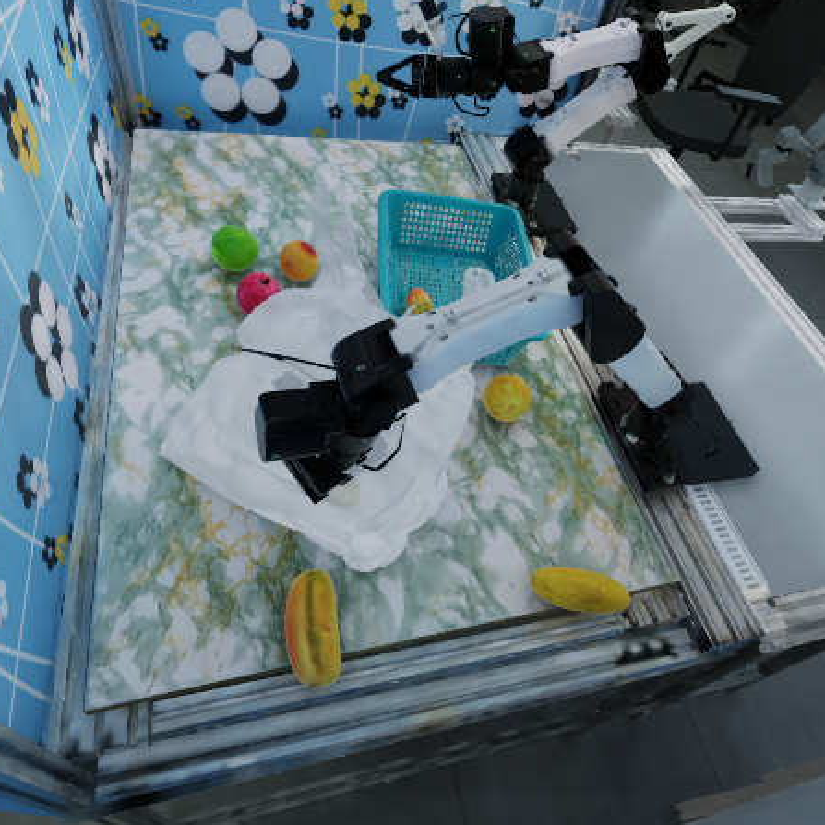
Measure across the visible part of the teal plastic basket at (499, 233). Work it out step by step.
True size ≈ 26.8 cm
Edges: (376, 253), (531, 253)
Apparent size = 531 − 376 = 155 px
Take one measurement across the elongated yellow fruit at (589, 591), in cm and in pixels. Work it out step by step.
True size ≈ 12.3 cm
Edges: (530, 581), (629, 598)
Apparent size = √((629 − 530)² + (598 − 581)²) = 100 px
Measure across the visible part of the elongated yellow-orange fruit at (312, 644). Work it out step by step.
True size ≈ 12.1 cm
Edges: (306, 572), (317, 688)
Apparent size = √((317 − 306)² + (688 − 572)²) = 117 px
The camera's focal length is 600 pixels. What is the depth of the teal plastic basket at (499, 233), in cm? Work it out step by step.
Depth = focal length × true size / apparent size = 600 × 26.8 / 155 = 103.7 cm
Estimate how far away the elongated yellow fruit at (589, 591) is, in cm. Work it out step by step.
Depth = focal length × true size / apparent size = 600 × 12.3 / 100 = 73.8 cm
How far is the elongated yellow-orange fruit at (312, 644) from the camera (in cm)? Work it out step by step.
Depth = focal length × true size / apparent size = 600 × 12.1 / 117 = 62.1 cm
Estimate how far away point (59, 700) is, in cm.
60.1
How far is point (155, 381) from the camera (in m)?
0.84
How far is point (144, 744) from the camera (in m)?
0.61
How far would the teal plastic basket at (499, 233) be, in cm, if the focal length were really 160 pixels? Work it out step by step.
Depth = focal length × true size / apparent size = 160 × 26.8 / 155 = 27.7 cm
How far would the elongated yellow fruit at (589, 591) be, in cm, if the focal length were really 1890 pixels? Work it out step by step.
Depth = focal length × true size / apparent size = 1890 × 12.3 / 100 = 232.5 cm
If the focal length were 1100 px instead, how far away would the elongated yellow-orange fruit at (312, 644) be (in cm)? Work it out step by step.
Depth = focal length × true size / apparent size = 1100 × 12.1 / 117 = 113.8 cm
